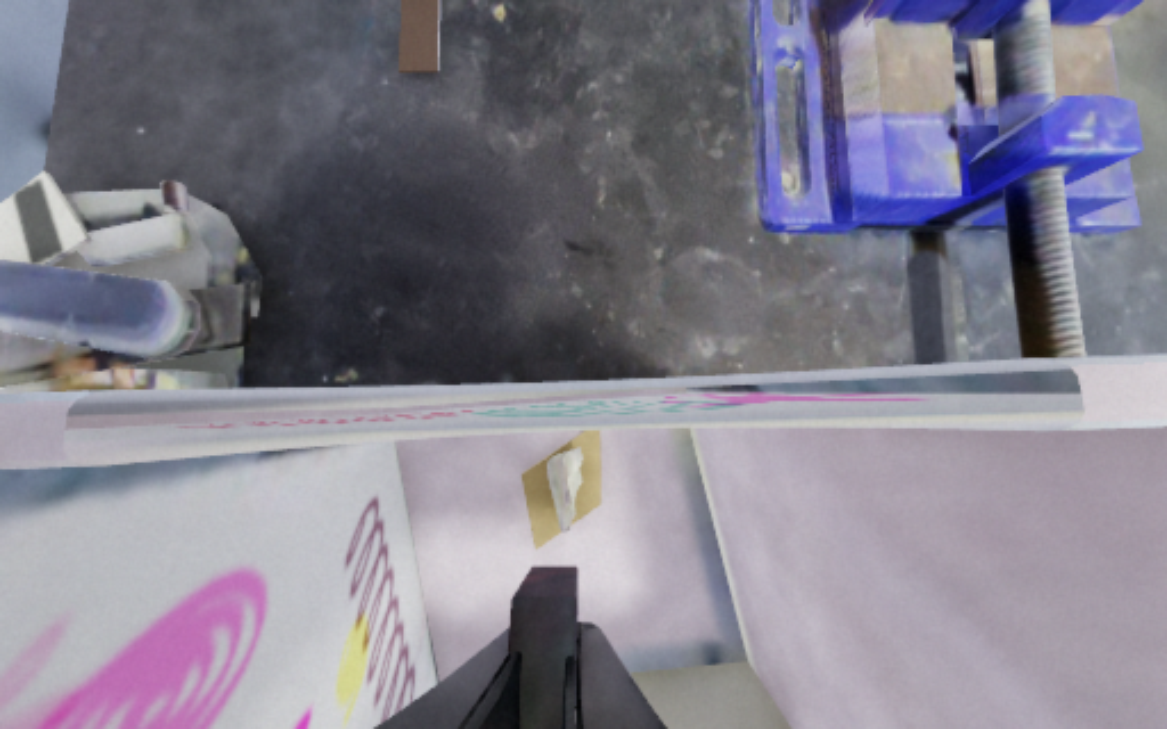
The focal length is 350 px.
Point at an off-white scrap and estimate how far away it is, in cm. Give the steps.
Pixel: (564, 486)
Endpoints: (559, 525), (566, 451)
Size in the image = √((566 − 559)² + (525 − 451)²) = 74 px
Actual size ≈ 2.6 cm
Depth = focal length × actual size / size in the image = 350 × 2.6 / 74 = 12.3 cm
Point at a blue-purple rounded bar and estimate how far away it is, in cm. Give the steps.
Pixel: (133, 324)
Endpoints: (93, 348), (103, 273)
Size in the image = √((103 − 93)² + (348 − 273)²) = 76 px
Actual size ≈ 2.7 cm
Depth = focal length × actual size / size in the image = 350 × 2.7 / 76 = 12.4 cm
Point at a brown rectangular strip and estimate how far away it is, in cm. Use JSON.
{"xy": [420, 12], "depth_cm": 17.2}
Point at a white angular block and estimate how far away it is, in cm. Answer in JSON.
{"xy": [39, 206], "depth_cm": 13.8}
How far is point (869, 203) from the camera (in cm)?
14.4
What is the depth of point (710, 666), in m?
0.14
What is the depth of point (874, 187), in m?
0.14
